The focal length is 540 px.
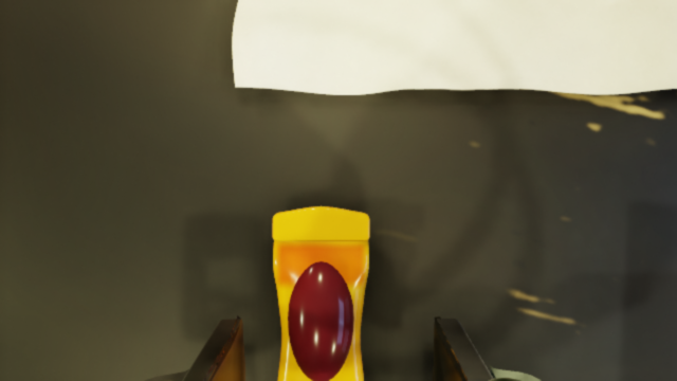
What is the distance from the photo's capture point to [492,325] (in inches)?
6.66

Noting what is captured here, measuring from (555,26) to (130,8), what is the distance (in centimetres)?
13.7

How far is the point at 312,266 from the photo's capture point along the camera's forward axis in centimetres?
15.4

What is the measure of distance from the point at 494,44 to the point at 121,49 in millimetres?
120

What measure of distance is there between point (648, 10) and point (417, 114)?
82 mm

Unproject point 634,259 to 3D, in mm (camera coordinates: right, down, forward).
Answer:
(95, 22, 172)

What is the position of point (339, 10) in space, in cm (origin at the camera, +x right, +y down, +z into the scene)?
(0.0, -5.8, 17.2)

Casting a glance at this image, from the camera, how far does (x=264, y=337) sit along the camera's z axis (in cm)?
16.7

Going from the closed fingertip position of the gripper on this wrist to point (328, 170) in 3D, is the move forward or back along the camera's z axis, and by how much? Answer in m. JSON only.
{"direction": "forward", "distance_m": 0.019}

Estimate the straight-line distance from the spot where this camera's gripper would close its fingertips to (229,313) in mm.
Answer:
38

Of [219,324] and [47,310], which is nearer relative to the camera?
[219,324]

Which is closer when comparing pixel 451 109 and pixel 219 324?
pixel 219 324

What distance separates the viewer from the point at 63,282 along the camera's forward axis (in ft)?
0.55

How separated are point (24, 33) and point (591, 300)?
0.20m

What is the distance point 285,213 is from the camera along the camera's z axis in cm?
15.4

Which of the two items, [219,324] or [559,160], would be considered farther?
[559,160]

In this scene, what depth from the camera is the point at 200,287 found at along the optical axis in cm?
16.8

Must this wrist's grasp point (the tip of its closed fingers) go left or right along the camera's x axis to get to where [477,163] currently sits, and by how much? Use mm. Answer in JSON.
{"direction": "right", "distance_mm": 45}

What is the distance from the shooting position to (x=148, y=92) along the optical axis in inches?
6.79

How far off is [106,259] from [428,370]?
0.11m

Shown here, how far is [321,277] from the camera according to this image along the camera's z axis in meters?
0.15

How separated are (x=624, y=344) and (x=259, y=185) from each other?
12.6cm

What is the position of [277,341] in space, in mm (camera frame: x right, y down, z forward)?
(-19, 47, 167)

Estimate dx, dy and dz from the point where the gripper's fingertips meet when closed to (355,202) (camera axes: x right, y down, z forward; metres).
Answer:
(0.006, -0.041, 0.019)

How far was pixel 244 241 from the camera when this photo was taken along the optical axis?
0.17 m
